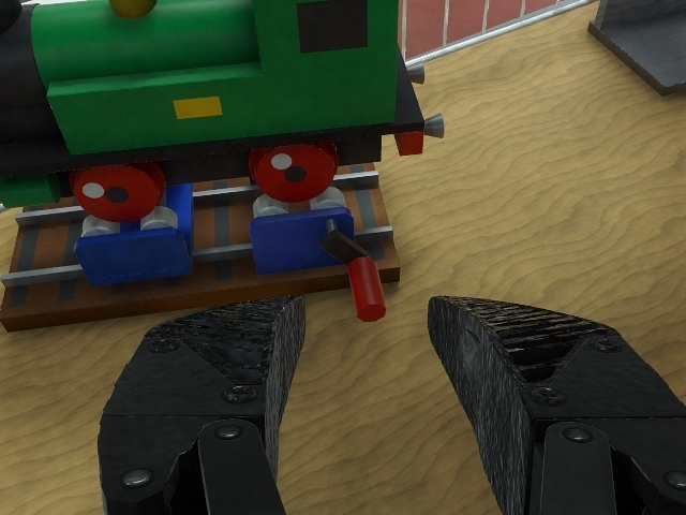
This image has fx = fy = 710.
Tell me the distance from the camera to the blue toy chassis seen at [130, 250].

253mm

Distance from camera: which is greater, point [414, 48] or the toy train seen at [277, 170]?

Point [414, 48]

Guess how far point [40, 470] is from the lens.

233mm

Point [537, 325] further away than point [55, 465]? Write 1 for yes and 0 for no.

0

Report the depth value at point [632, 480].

90mm

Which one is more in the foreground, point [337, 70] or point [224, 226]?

Point [337, 70]

